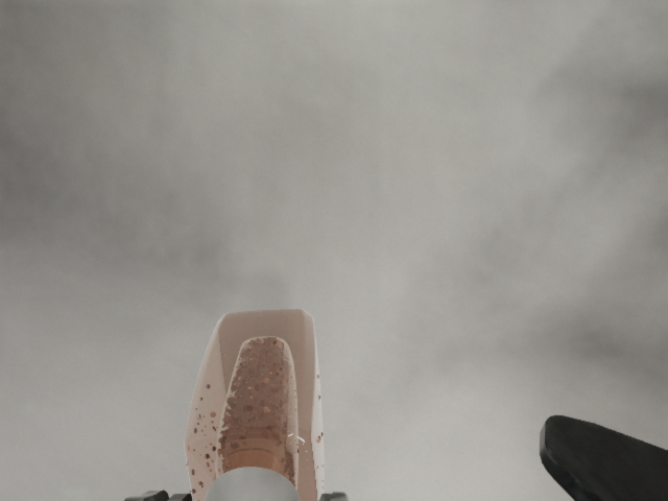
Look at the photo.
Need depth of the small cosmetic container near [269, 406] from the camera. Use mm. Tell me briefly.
It's about 120 millimeters away.
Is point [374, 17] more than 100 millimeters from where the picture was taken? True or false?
True
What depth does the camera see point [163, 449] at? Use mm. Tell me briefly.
Roughly 199 millimeters from the viewpoint.
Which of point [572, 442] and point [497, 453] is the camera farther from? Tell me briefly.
Point [497, 453] is further.
